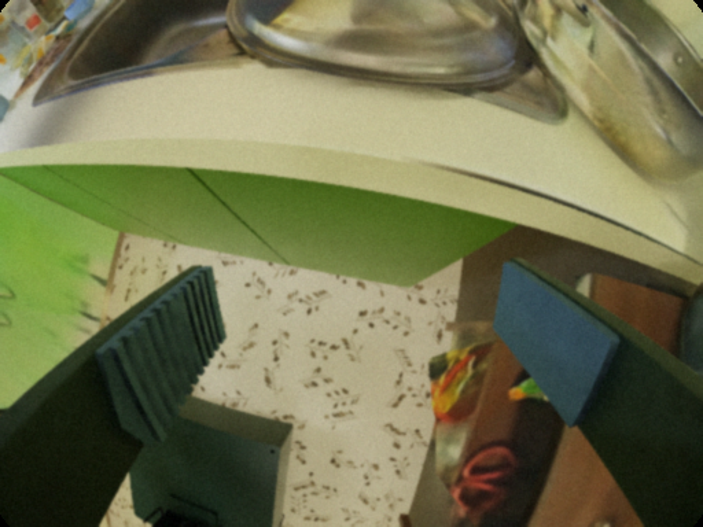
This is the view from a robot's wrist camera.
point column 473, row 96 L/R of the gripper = right
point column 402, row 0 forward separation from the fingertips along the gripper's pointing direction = 154 mm
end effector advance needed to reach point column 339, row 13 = 151 mm
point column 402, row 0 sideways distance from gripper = right: 42 mm
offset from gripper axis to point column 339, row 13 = left: 9 mm, up: 168 mm
